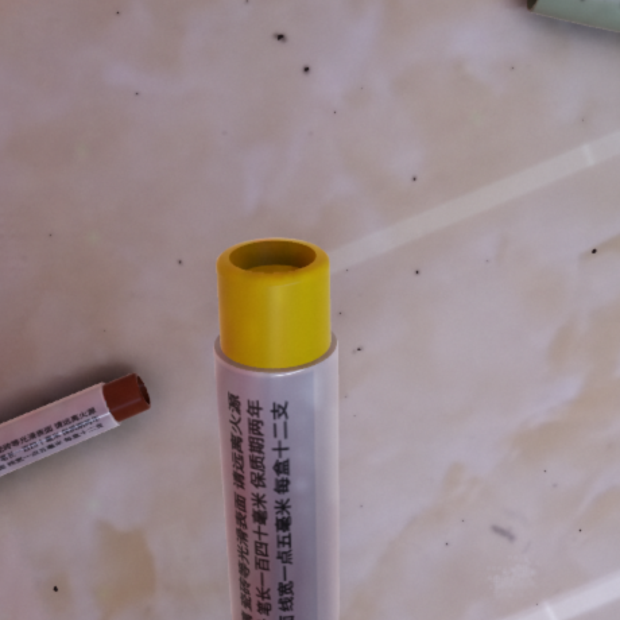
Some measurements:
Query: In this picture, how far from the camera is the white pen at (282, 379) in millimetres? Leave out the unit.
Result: 60
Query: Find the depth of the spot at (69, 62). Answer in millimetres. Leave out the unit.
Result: 173
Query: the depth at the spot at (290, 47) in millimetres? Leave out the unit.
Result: 175
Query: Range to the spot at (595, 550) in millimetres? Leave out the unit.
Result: 184
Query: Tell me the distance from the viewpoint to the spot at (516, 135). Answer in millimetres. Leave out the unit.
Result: 178
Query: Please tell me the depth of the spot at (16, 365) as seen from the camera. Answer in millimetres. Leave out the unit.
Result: 177
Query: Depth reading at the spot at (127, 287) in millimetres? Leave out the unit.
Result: 177
